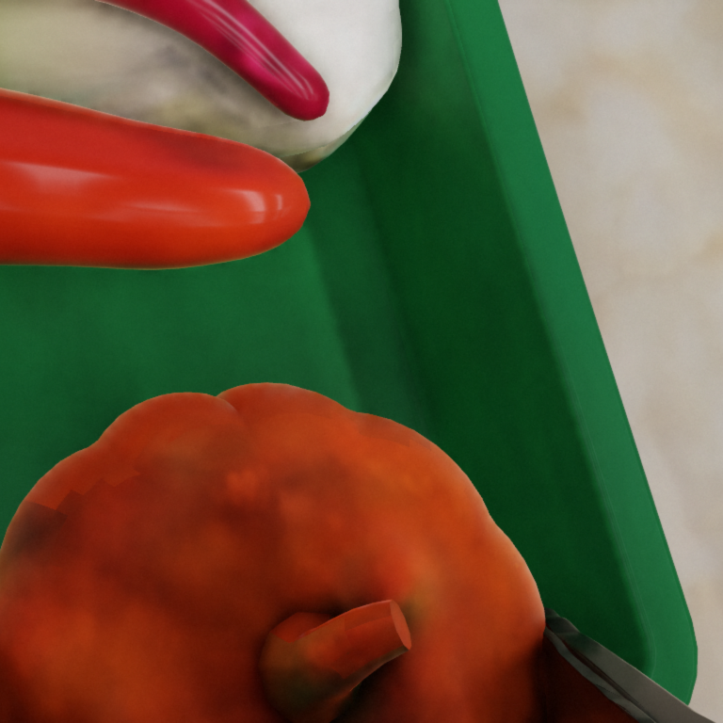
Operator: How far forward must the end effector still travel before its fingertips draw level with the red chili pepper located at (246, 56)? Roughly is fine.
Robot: Along the gripper's pointing direction, the red chili pepper located at (246, 56) lies ahead of the fingertips by 9 cm.
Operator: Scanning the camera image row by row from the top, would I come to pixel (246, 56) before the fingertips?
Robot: Yes.
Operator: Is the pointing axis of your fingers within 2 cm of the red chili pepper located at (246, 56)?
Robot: No
